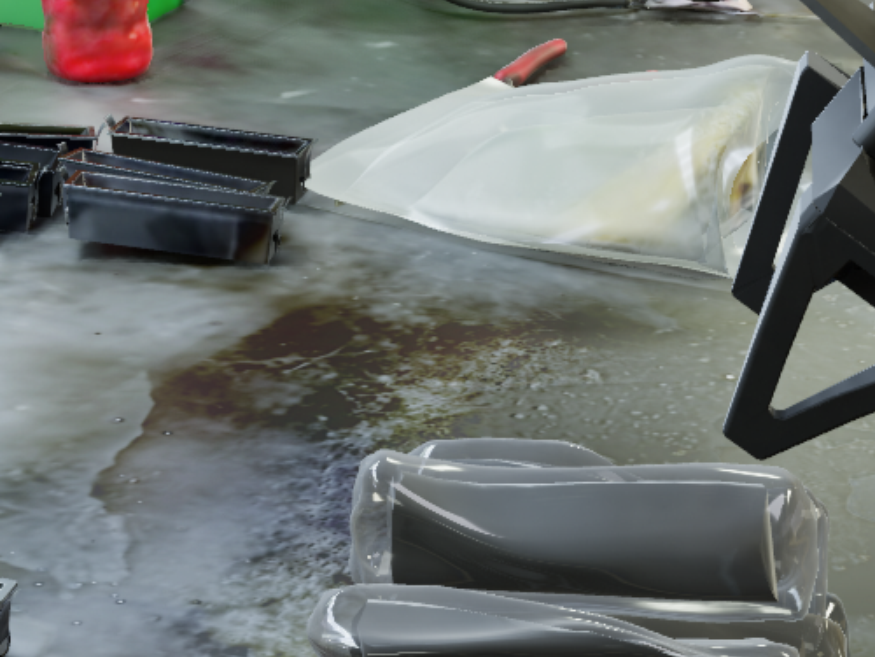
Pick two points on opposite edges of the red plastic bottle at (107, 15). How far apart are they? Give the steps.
True size ≈ 7.2 cm
Opposite edges: (44, 15), (146, 15)
Size in pixels = 146 − 44 = 102 px
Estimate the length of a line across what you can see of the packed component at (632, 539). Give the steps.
True size ≈ 14.6 cm
Opposite edges: (350, 529), (817, 546)
Size in pixels = √((817 − 350)² + (546 − 529)²) = 467 px
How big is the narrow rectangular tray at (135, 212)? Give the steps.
True size ≈ 12.7 cm
Opposite edges: (66, 203), (281, 232)
Size in pixels = √((281 − 66)² + (232 − 203)²) = 217 px
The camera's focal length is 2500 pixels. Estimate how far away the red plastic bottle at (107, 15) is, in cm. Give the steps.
Distance from the camera = focal length × true size ÷ size in pixels = 2500 × 7.2 ÷ 102 = 176.5 cm
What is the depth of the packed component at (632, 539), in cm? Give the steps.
Distance from the camera = focal length × true size ÷ size in pixels = 2500 × 14.6 ÷ 467 = 78.2 cm
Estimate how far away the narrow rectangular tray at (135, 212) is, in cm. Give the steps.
Distance from the camera = focal length × true size ÷ size in pixels = 2500 × 12.7 ÷ 217 = 146.3 cm
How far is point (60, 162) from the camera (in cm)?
155.5
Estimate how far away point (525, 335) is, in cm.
142.6
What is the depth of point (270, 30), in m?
1.943
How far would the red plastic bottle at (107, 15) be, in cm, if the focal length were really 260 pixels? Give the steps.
Distance from the camera = focal length × true size ÷ size in pixels = 260 × 7.2 ÷ 102 = 18.4 cm
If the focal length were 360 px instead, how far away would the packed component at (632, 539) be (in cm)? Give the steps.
Distance from the camera = focal length × true size ÷ size in pixels = 360 × 14.6 ÷ 467 = 11.3 cm
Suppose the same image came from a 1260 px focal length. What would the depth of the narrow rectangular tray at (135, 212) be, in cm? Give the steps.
Distance from the camera = focal length × true size ÷ size in pixels = 1260 × 12.7 ÷ 217 = 73.7 cm
